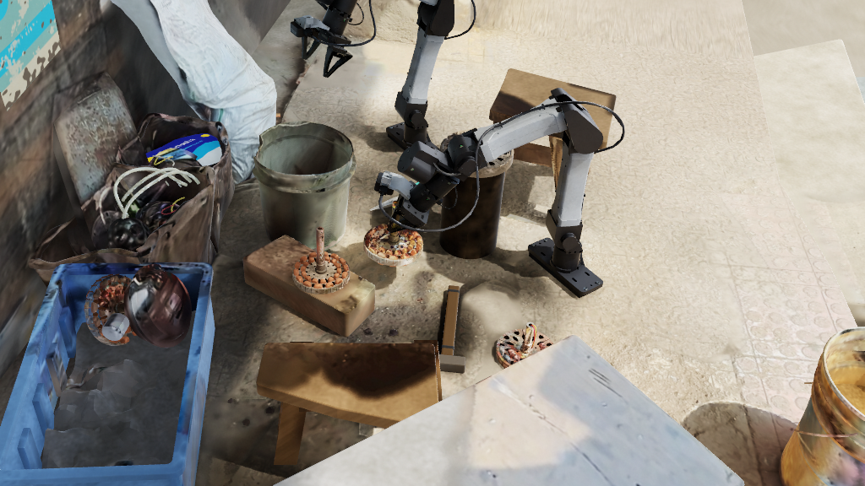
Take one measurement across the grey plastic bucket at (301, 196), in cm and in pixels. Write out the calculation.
Real span ≈ 21.9 cm
Opposite edges: (254, 175), (348, 191)
Span in the image = √((348 − 254)² + (191 − 175)²) = 95 px
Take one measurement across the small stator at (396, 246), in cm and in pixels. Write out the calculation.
Real span ≈ 13.2 cm
Opposite edges: (364, 239), (421, 253)
Span in the image = √((421 − 364)² + (253 − 239)²) = 59 px
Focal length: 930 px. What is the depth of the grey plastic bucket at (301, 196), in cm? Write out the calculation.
Distance from the camera = focal length × real span / span in the image = 930 × 21.9 / 95 = 214.4 cm
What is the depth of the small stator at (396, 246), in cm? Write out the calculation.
Distance from the camera = focal length × real span / span in the image = 930 × 13.2 / 59 = 208.1 cm
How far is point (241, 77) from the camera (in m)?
2.307
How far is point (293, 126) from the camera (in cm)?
220.6
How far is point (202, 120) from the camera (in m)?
2.303
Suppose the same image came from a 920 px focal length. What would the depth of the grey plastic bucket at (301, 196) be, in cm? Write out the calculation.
Distance from the camera = focal length × real span / span in the image = 920 × 21.9 / 95 = 212.1 cm
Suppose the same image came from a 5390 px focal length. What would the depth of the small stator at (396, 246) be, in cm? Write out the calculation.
Distance from the camera = focal length × real span / span in the image = 5390 × 13.2 / 59 = 1205.9 cm
